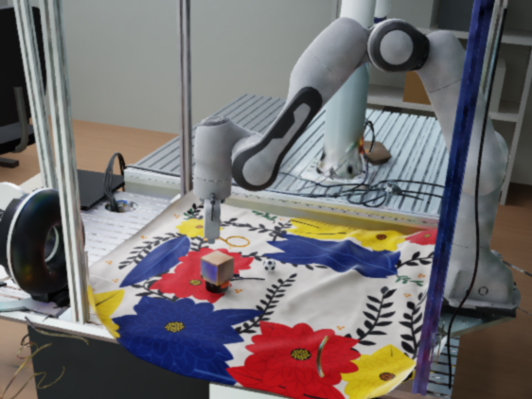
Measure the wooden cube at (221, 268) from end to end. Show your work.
True span ≈ 8.2 cm
Edge pixels: (200, 268), (233, 268)
Apparent span = 233 − 200 = 33 px
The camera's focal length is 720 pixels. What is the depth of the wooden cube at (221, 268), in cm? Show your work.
Depth = focal length × true span ÷ apparent span = 720 × 8.2 ÷ 33 = 178.9 cm
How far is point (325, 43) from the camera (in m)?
1.530
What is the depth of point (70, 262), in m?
1.580
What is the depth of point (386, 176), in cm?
247.1
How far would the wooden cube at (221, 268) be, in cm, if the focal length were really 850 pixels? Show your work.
Depth = focal length × true span ÷ apparent span = 850 × 8.2 ÷ 33 = 211.2 cm
